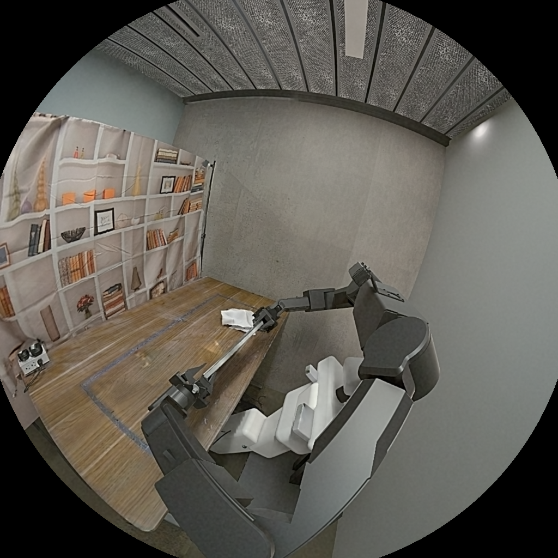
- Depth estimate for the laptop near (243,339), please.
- 0.63 metres
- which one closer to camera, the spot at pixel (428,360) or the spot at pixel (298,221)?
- The spot at pixel (428,360)
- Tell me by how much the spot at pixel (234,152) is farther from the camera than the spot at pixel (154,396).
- 0.83 metres
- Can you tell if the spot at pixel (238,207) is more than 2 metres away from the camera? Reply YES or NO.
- NO
